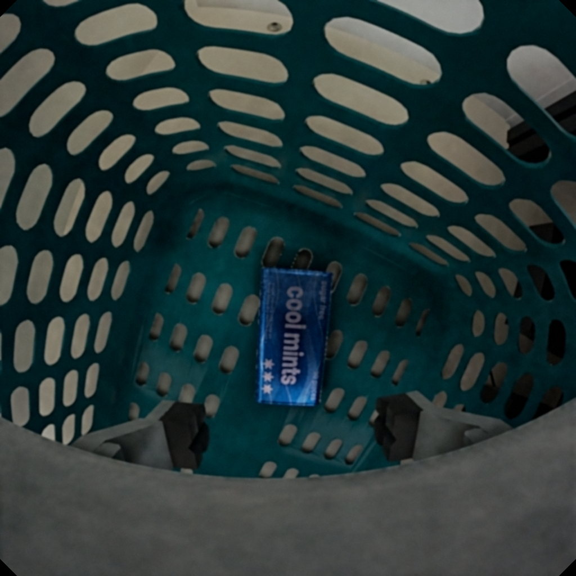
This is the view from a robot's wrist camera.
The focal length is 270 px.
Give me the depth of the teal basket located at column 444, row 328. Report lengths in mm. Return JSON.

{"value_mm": 158}

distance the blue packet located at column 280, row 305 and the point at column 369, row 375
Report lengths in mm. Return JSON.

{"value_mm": 78}

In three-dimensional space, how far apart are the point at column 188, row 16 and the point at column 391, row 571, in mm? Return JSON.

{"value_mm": 103}

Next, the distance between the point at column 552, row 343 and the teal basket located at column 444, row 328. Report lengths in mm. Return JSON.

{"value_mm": 113}

